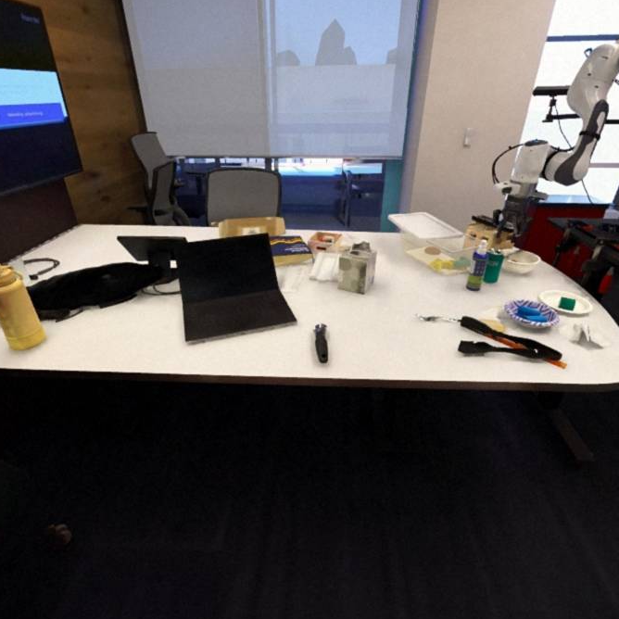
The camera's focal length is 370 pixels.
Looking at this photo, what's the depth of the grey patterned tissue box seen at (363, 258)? 129 centimetres
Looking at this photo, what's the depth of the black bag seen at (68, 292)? 121 centimetres
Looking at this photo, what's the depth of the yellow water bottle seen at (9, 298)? 97 centimetres
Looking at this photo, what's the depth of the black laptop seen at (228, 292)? 130 centimetres
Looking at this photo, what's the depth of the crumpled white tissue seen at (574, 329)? 114 centimetres
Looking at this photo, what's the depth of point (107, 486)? 151 centimetres
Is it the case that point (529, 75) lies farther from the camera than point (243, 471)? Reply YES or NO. YES
